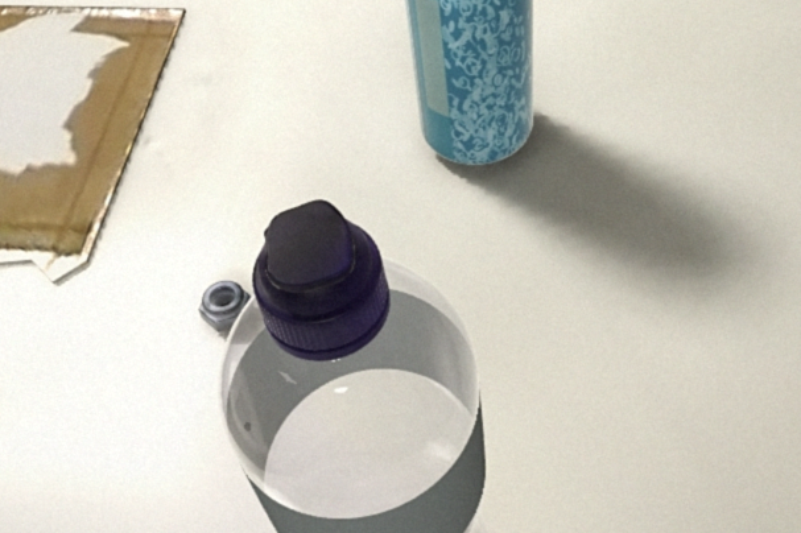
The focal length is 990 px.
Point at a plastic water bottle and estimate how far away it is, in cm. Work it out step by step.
Pixel: (306, 396)
Opposite edges: (217, 390), (477, 369)
Apparent size = √((477 − 217)² + (390 − 369)²) = 261 px
Actual size ≈ 6.8 cm
Depth = focal length × actual size / apparent size = 990 × 6.8 / 261 = 25.8 cm
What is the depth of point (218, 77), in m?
0.62
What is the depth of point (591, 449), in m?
0.45
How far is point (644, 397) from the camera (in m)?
0.46
